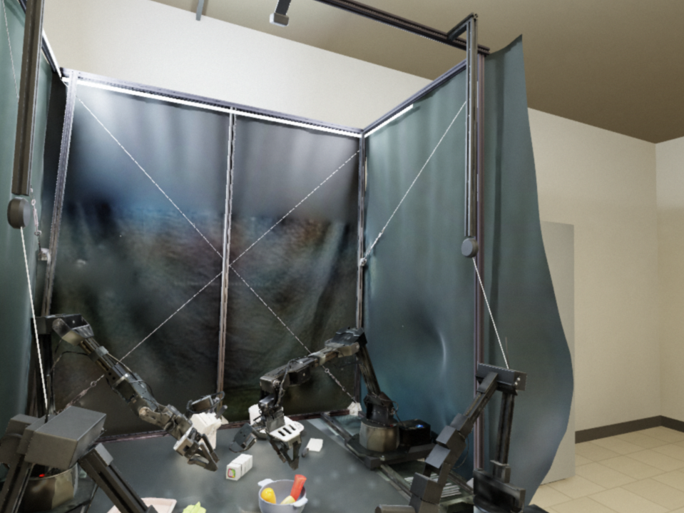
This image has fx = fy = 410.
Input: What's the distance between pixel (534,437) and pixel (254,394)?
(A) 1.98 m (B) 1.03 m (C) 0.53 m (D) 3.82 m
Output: B
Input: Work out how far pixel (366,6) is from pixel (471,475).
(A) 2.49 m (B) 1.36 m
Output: B
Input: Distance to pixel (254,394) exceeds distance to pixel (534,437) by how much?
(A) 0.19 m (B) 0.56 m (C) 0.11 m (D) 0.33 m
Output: B
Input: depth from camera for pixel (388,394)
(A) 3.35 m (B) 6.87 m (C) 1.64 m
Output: C
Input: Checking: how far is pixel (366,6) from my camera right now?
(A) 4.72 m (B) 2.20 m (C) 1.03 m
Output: C
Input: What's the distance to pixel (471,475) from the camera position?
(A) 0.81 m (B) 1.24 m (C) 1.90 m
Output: B
